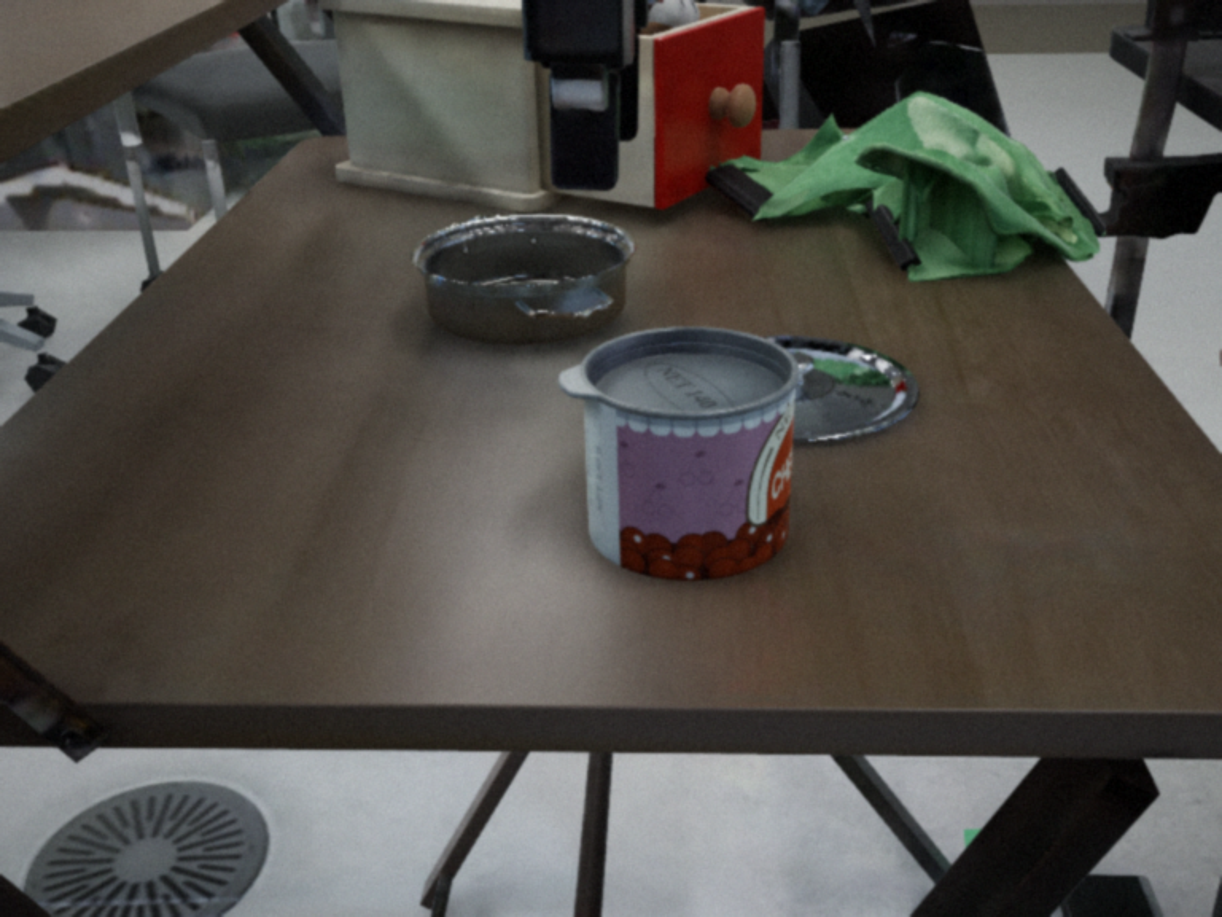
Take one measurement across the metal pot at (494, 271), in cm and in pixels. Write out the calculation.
Real size ≈ 8.6 cm
Edges: (425, 280), (625, 280)
Size in pixels = 625 - 425 = 200 px
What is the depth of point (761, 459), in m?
0.379
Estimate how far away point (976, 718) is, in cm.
33.5
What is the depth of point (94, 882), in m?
1.248
